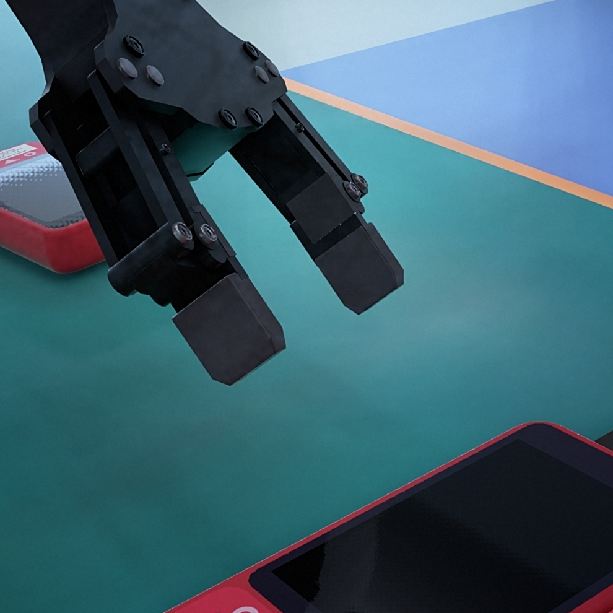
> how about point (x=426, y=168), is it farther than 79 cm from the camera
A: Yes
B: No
B
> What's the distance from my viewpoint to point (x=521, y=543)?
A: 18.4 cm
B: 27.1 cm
B
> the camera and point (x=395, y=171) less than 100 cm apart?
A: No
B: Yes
B
